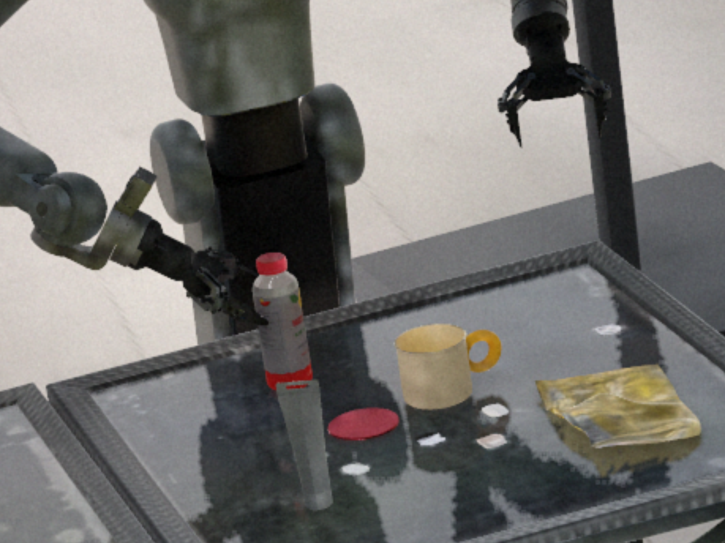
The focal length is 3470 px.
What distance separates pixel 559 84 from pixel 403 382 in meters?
0.465

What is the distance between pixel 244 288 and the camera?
4.744 meters

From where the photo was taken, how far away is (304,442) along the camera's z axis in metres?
4.145

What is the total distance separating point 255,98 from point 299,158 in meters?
0.119

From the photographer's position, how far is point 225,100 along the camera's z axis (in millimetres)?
4607

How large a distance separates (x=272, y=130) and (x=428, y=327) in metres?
0.392

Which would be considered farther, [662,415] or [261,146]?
[261,146]

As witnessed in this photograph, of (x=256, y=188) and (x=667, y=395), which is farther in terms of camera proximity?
(x=256, y=188)

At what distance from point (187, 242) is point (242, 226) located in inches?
5.46

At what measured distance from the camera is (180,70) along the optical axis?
4634 mm

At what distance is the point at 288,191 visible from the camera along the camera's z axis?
4.693 m

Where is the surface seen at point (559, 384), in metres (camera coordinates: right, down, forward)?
(0.250, 0.143, 4.400)

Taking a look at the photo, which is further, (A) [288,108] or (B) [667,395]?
(A) [288,108]

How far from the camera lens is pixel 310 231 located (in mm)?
4735

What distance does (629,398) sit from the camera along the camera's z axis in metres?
4.332

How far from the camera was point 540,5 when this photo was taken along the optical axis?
4607 millimetres

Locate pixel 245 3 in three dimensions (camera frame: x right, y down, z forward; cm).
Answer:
(-15.3, -35.1, 455.2)
